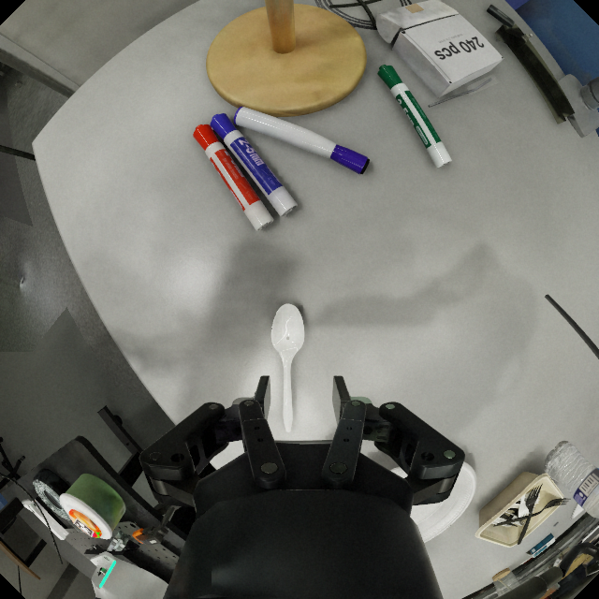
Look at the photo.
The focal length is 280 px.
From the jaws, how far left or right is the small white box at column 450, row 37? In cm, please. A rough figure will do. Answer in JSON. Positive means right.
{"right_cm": 16}
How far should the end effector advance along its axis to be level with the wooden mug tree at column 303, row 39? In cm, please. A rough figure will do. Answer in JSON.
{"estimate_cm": 5}
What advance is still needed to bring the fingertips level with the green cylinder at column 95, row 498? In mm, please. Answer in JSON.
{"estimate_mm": 38}
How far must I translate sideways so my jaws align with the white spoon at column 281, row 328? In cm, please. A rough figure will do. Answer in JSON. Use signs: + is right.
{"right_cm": -2}
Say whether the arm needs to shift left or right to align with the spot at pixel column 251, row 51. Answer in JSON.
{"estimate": "left"}
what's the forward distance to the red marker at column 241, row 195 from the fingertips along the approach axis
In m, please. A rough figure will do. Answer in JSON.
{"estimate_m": 0.05}
